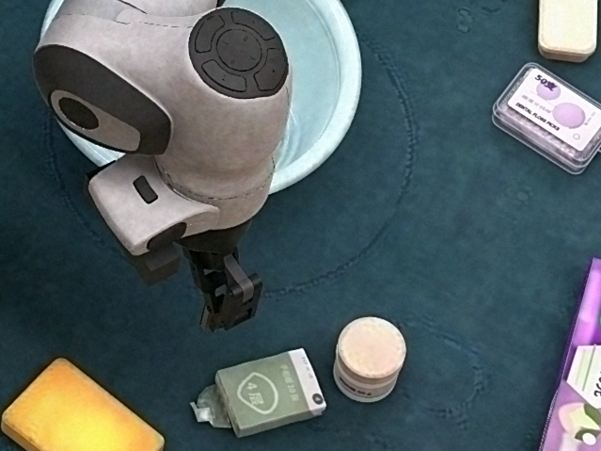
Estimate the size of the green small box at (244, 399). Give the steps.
True span ≈ 10.2 cm
Opposite edges: (195, 413), (316, 379)
Span in the image = √((316 - 195)² + (413 - 379)²) = 126 px
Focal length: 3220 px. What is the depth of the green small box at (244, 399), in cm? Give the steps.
Distance = focal length × true span / span in the image = 3220 × 10.2 / 126 = 260.7 cm
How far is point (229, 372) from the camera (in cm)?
259.9
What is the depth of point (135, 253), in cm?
227.8
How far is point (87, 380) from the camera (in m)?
2.565
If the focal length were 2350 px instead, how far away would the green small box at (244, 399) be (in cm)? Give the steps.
Distance = focal length × true span / span in the image = 2350 × 10.2 / 126 = 190.2 cm
